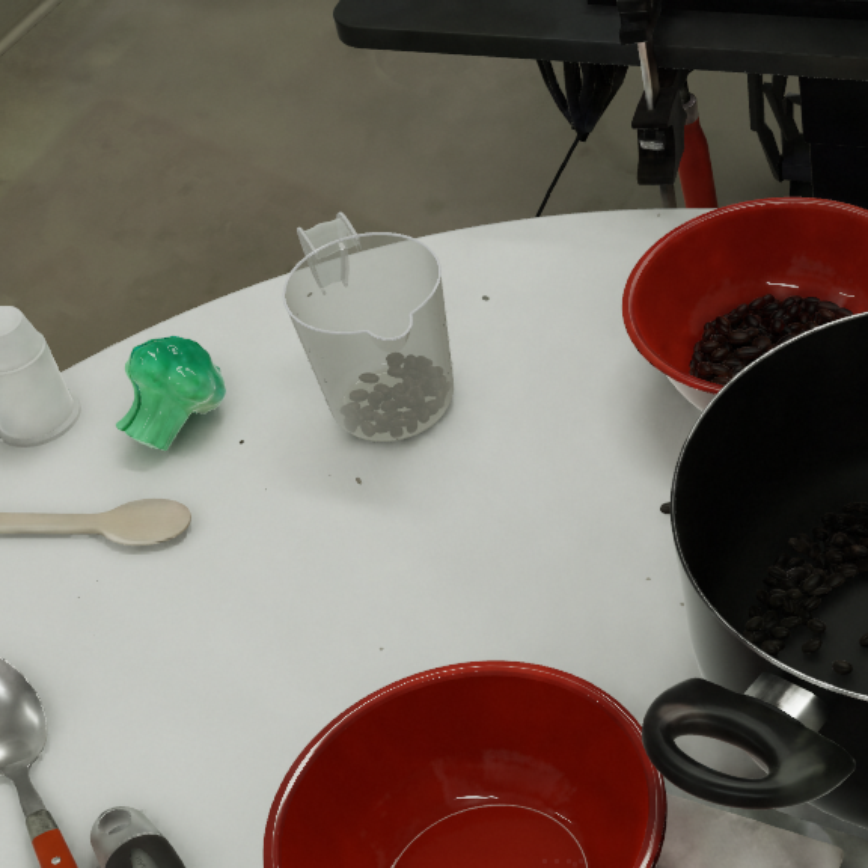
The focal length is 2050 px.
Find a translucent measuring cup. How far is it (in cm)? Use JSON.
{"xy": [386, 309], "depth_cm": 110.8}
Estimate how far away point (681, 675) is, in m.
0.950
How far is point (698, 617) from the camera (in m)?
0.859
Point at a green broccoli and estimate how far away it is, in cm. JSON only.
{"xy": [172, 366], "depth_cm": 107.6}
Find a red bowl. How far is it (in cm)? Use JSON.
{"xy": [806, 231], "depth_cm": 111.9}
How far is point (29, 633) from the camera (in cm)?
100.6
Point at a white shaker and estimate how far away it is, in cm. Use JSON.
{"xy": [24, 406], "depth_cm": 109.2}
